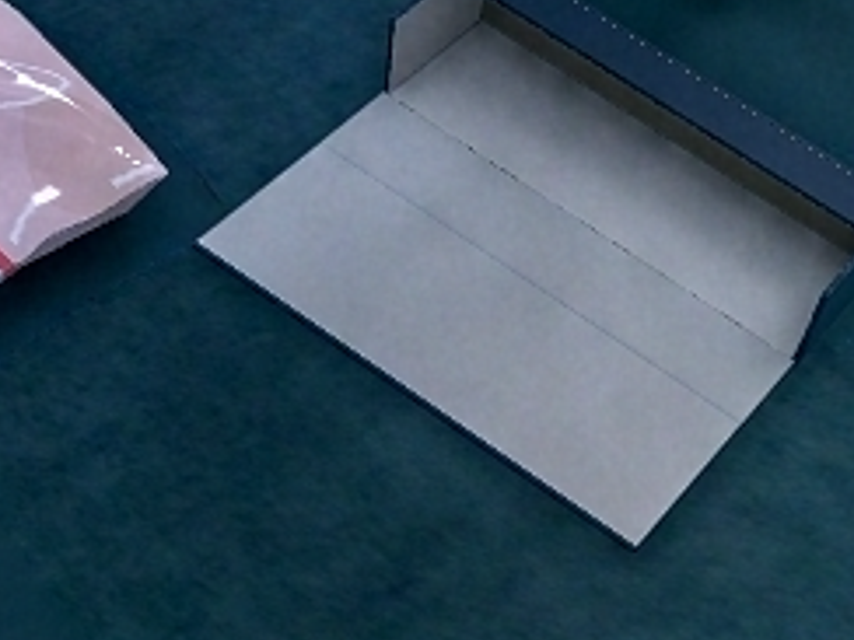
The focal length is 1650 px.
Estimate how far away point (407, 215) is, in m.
0.48
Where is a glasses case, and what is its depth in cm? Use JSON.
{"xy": [470, 218], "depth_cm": 48.5}
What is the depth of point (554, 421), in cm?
45.2
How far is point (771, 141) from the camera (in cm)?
48.5
